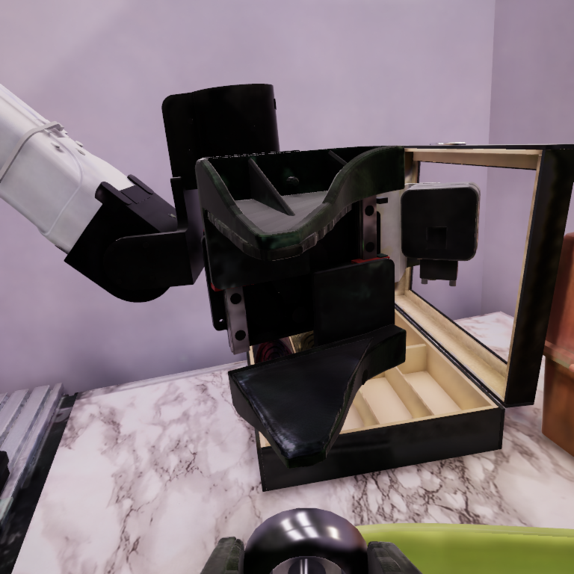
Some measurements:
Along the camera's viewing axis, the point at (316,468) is 42.2 centimeters out.
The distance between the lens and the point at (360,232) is 23.7 centimeters.
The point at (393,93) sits 69.1 centimeters from the camera.
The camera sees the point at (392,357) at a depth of 23.8 centimeters.
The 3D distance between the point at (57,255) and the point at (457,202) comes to 58.5 centimeters.
